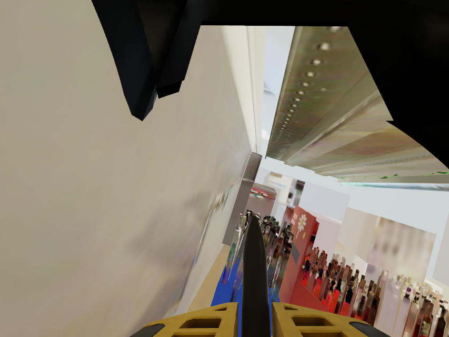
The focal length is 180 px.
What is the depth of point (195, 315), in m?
0.06
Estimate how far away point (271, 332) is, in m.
0.24
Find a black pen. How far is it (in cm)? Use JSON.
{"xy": [258, 306], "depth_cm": 7.1}
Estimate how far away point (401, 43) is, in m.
0.02
